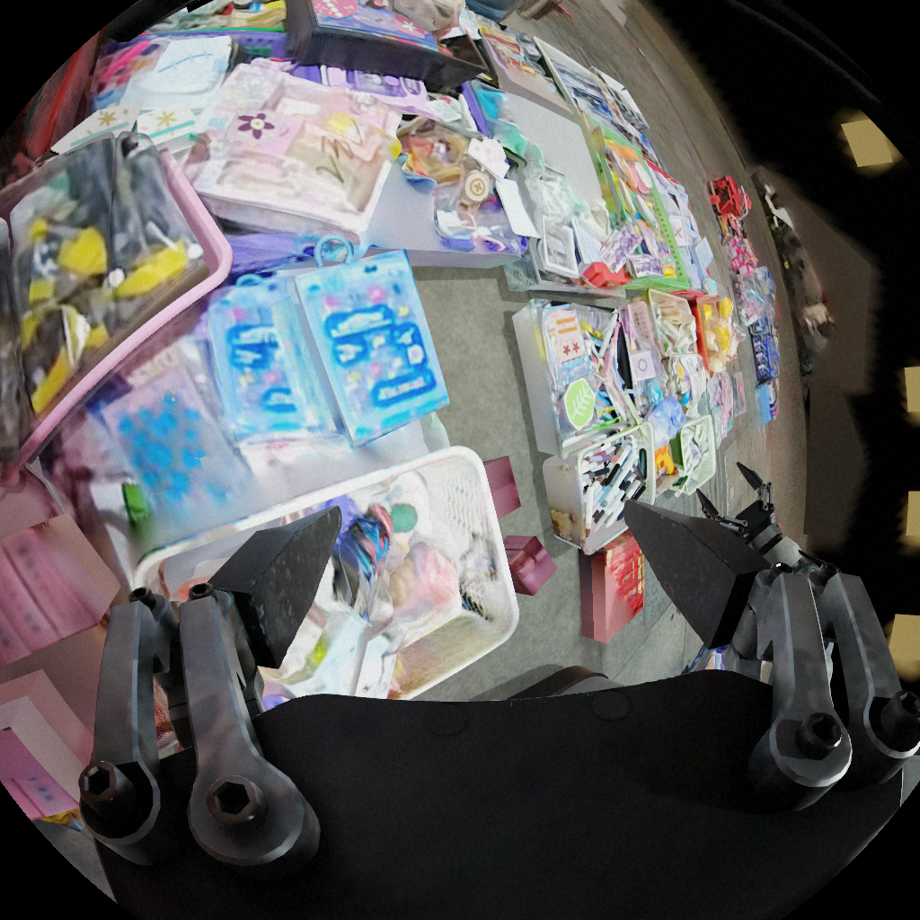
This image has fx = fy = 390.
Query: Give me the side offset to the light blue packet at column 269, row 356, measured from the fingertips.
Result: The lateral shift required before the jaws line up with the light blue packet at column 269, row 356 is 153 millimetres left.
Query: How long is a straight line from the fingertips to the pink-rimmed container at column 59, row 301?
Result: The Euclidean distance from the gripper fingertips to the pink-rimmed container at column 59, row 301 is 282 millimetres.
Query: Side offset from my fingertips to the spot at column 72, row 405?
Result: Taken left-right from the claw, the spot at column 72, row 405 is located 250 millimetres left.
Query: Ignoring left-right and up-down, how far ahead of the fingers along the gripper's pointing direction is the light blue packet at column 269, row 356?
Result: Along the tool axis, the light blue packet at column 269, row 356 sits beyond the tool tip by 158 millimetres.
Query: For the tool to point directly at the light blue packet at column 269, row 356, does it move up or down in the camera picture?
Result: In the wrist camera image, pointing straight at the light blue packet at column 269, row 356 requires the gripper to move up.
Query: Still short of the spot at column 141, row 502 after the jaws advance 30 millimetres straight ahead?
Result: yes
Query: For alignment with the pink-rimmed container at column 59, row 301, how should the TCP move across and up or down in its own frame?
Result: In the gripper's own frame, pointing the fingers straight at the pink-rimmed container at column 59, row 301 calls for a shift of 258 millimetres left and 108 millimetres up.
